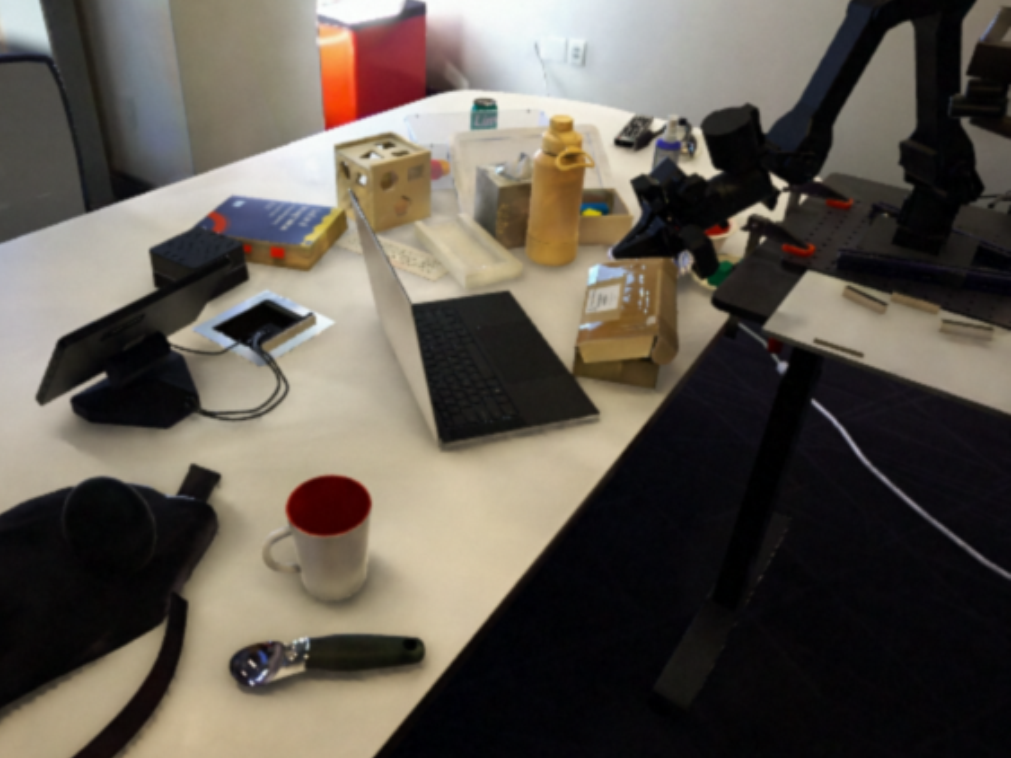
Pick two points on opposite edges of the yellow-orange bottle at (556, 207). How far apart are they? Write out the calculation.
Actual size ≈ 8.7 cm
Endpoints: (530, 205), (579, 210)
Size in pixels = √((579 - 530)² + (210 - 205)²) = 49 px
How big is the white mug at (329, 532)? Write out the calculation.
Actual size ≈ 11.7 cm
Endpoints: (303, 580), (358, 482)
Size in pixels = √((358 - 303)² + (580 - 482)²) = 112 px
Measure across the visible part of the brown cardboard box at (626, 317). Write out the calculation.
Actual size ≈ 14.5 cm
Endpoints: (581, 310), (676, 326)
Size in pixels = √((676 - 581)² + (326 - 310)²) = 96 px
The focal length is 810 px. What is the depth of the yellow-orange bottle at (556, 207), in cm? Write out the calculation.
Distance = focal length · actual size / size in pixels = 810 · 8.7 / 49 = 143.8 cm
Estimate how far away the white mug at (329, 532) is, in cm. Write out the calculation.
Distance = focal length · actual size / size in pixels = 810 · 11.7 / 112 = 84.6 cm
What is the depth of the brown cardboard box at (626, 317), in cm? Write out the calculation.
Distance = focal length · actual size / size in pixels = 810 · 14.5 / 96 = 122.3 cm
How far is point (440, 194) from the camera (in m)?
1.74
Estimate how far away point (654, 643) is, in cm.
167.9
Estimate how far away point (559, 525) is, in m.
0.95
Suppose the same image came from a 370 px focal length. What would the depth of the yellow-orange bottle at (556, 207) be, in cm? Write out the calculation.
Distance = focal length · actual size / size in pixels = 370 · 8.7 / 49 = 65.7 cm
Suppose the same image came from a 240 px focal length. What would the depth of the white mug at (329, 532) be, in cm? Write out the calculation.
Distance = focal length · actual size / size in pixels = 240 · 11.7 / 112 = 25.1 cm
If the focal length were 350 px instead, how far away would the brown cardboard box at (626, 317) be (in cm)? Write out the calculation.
Distance = focal length · actual size / size in pixels = 350 · 14.5 / 96 = 52.9 cm
